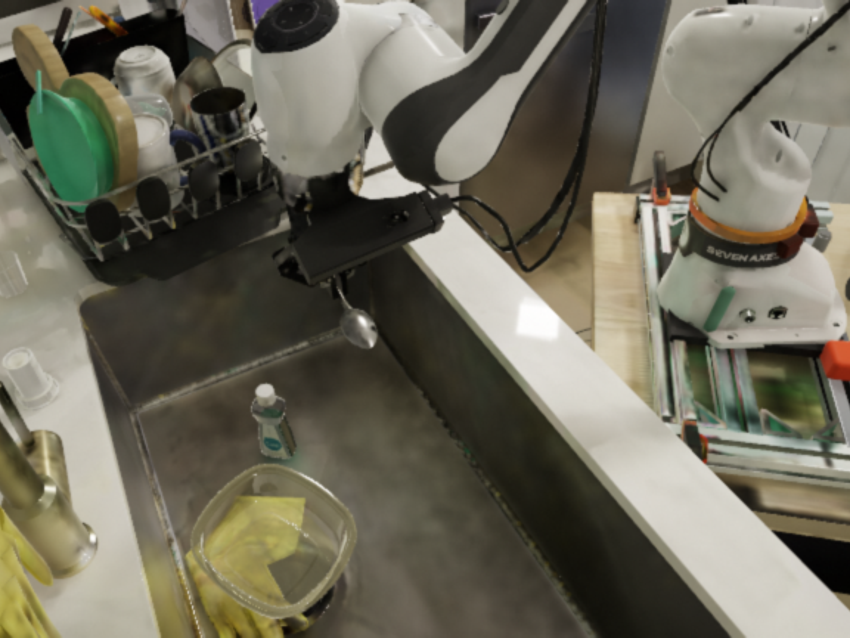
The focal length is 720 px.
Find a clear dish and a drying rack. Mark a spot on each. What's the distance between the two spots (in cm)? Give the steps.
Clear dish: at (288, 535), depth ≈ 87.1 cm
Drying rack: at (96, 235), depth ≈ 79.0 cm
Offset across the image ≈ 41.0 cm
Depth offset = 87.1 - 79.0 = 8.1 cm
Straight-line distance = sqrt(offset across the image^2 + depth offset^2) = sqrt(41.0^2 + 8.1^2) = 41.8 cm
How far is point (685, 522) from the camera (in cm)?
60.1
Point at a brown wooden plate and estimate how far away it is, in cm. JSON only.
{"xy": [81, 112], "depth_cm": 77.7}
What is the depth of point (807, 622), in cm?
53.6
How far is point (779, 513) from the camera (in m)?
0.79
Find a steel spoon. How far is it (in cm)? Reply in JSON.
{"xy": [357, 324], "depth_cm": 80.3}
